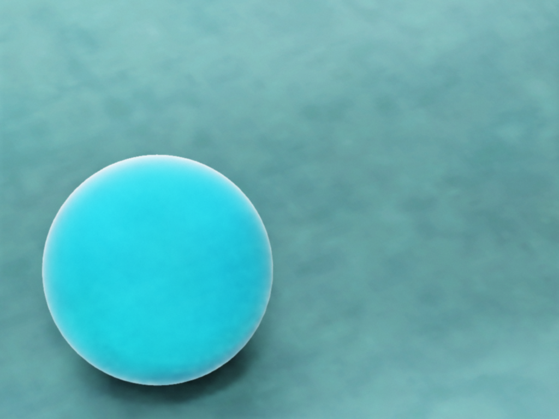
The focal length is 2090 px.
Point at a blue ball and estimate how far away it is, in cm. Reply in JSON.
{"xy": [194, 294], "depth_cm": 55.3}
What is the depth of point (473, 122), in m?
0.68
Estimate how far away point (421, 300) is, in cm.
62.1
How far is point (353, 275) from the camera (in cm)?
62.8
